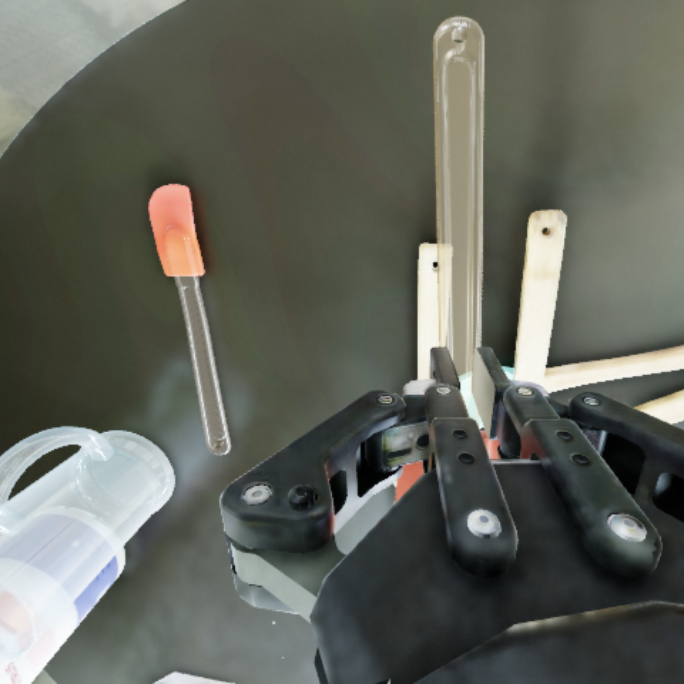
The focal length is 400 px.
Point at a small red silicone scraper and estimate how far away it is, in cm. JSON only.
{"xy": [183, 242], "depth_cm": 31.4}
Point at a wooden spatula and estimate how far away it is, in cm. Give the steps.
Pixel: (533, 351)
Edges: (521, 294), (555, 298)
Apparent size = √((555 - 521)² + (298 - 294)²) = 34 px
Real size ≈ 2.5 cm
Depth = focal length · real size / apparent size = 400 · 2.5 / 34 = 29.4 cm
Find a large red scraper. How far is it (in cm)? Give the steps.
Pixel: (463, 291)
Edges: (436, 222), (482, 222)
Apparent size = 482 - 436 = 46 px
Real size ≈ 1.9 cm
Depth = focal length · real size / apparent size = 400 · 1.9 / 46 = 16.5 cm
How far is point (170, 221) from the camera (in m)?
0.313
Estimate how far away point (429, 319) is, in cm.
32.1
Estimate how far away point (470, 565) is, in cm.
6.8
